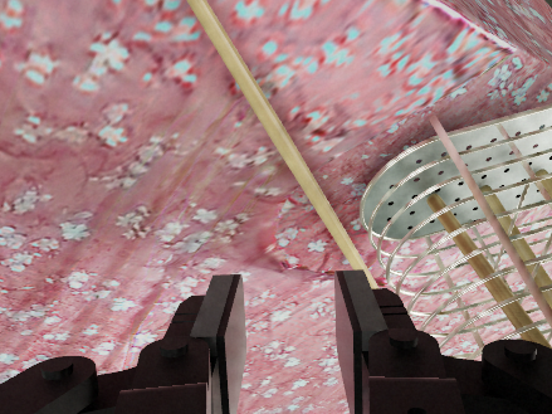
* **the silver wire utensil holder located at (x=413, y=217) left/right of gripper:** right
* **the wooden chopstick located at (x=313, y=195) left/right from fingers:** right 0.011 meters
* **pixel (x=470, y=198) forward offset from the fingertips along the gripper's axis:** 0.114 meters
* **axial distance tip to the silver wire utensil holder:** 0.176 meters
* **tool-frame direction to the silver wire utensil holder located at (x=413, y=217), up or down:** down
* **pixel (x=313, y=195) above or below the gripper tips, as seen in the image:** above
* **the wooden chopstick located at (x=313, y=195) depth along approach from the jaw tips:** 0.143 meters
